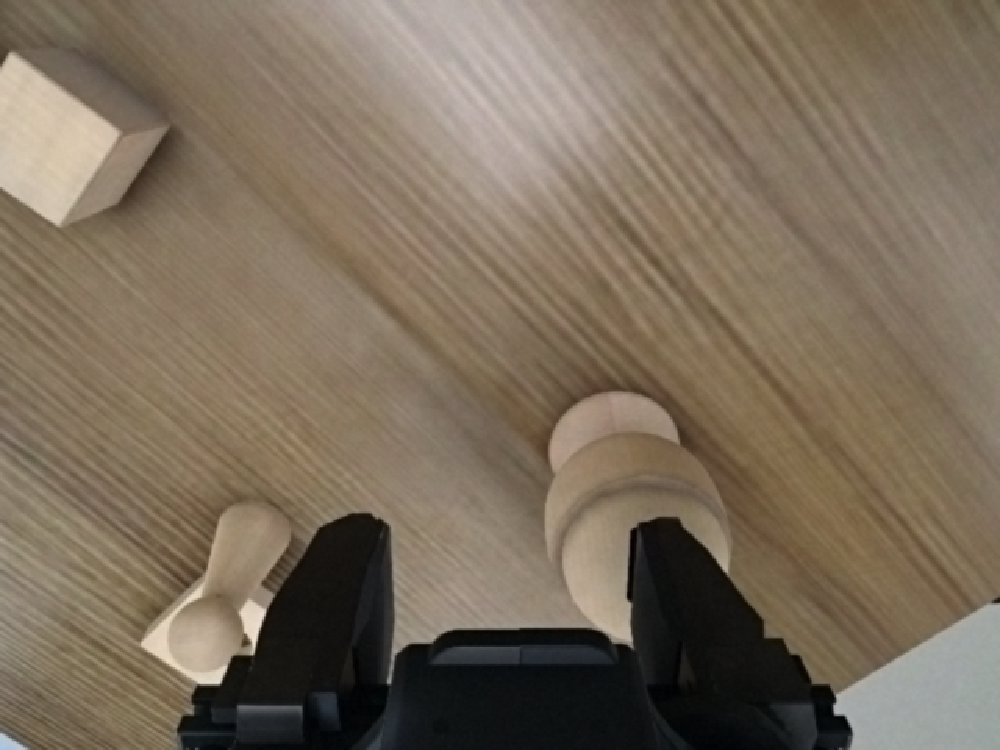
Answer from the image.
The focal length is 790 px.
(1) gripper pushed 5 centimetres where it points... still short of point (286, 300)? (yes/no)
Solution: yes
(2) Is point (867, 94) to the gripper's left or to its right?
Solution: right
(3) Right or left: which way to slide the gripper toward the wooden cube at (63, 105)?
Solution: left
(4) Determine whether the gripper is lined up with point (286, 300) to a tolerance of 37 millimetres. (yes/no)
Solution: no
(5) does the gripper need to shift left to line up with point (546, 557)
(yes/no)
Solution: no
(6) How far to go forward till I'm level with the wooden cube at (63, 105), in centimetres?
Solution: 6.2
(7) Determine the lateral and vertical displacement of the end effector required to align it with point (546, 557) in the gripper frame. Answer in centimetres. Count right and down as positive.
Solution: (1.3, 6.8)
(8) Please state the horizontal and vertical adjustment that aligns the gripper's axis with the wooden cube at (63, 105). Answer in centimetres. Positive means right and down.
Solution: (-10.5, -8.5)
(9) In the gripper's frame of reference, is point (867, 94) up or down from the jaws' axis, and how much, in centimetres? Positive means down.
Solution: -8.4
